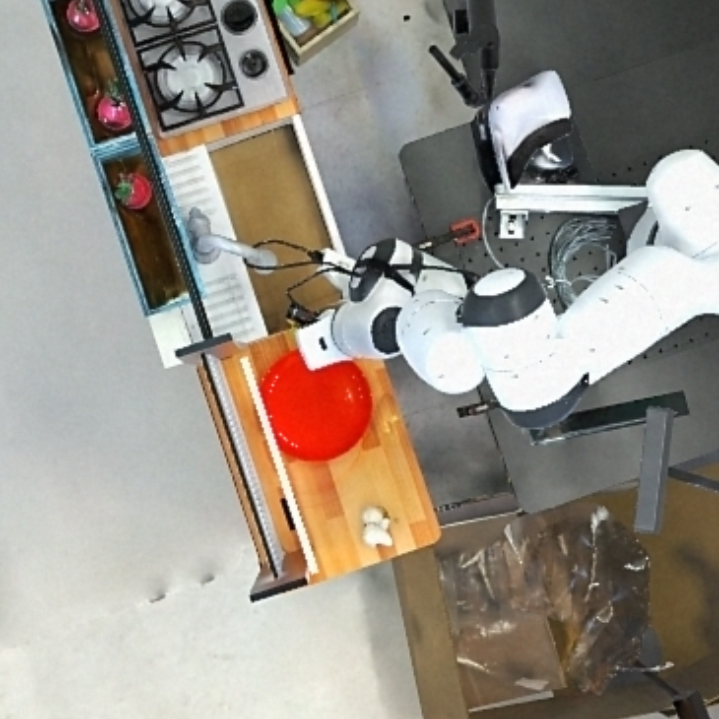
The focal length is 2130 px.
How distant is the spot at pixel (562, 377) from the spot at pixel (107, 708)? I need it in meters. -> 1.52
I need to know: is the spot at pixel (107, 708) nearer the camera than the spot at pixel (664, 62) is? True or false? -> False.
closest to cam between the spot at pixel (229, 71) and the spot at pixel (562, 377)? -> spot at pixel (562, 377)
Depth to the spot at pixel (28, 436), please. I need it in meters. -> 3.95
